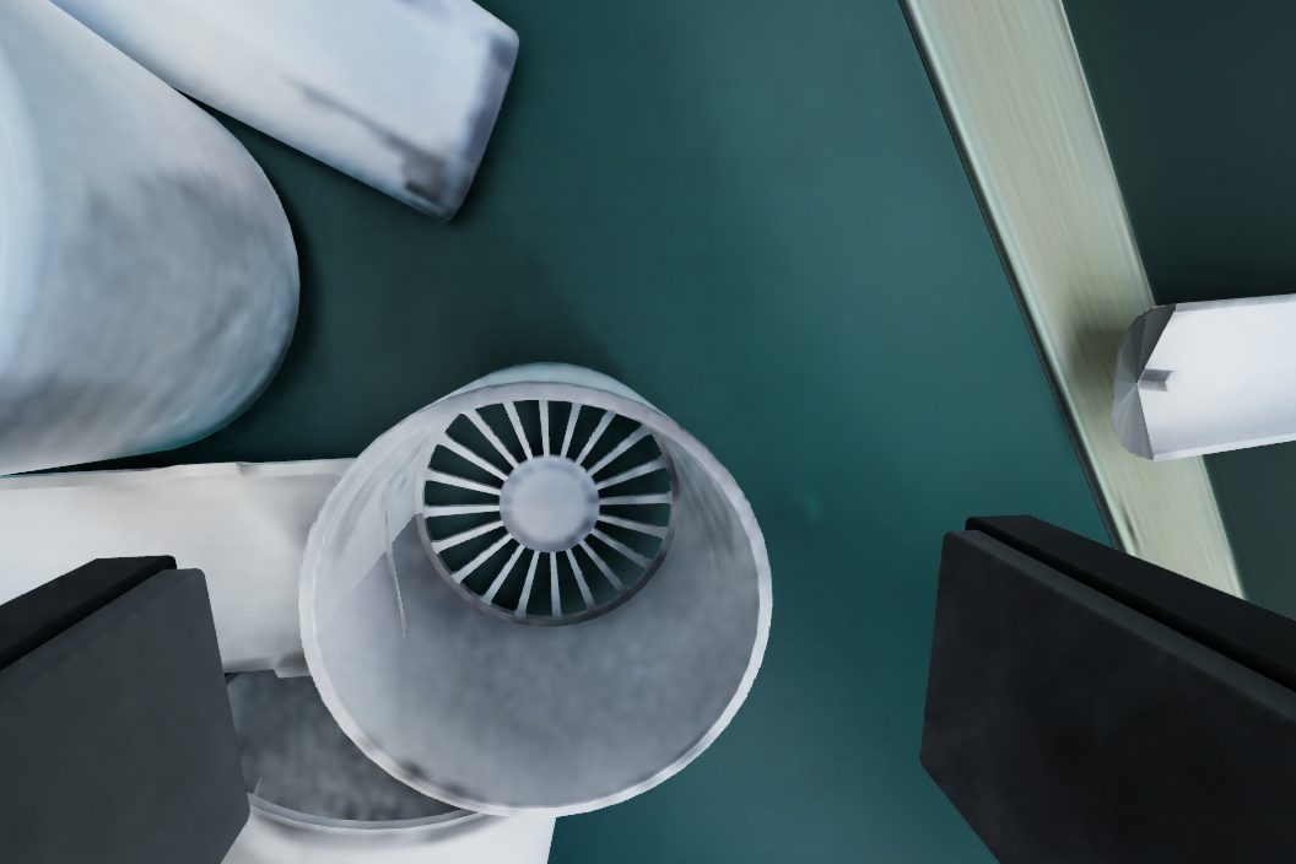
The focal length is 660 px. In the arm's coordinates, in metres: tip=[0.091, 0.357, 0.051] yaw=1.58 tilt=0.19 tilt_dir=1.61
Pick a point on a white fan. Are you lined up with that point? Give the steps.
White fan: pixel (1272, 384)
Going straight down, the gripper lands at: (513, 502)
Gap right in the picture ≈ 0.184 m
Gap up in the picture ≈ 0.016 m
Picture right, in the arm's axes = (cos(yaw), sin(yaw)) = (cos(1.58), sin(1.58)) = (-0.009, 1.000)
Picture up, in the arm's axes = (-sin(yaw), cos(yaw)) = (-1.000, -0.009)
Move = gap right * picture right + gap up * picture up = 0.184 * (-0.009, 1.000) + 0.016 * (-1.000, -0.009) = (-0.018, 0.184) m
Target = tip + move = (0.091, 0.357) + (-0.018, 0.184) = (0.073, 0.541) m
Distance to move = sqrt((-0.018)^2 + 0.184^2) = 0.185 m
Lined up (within 0.02 m)? 0.185 >= 0.02, so no
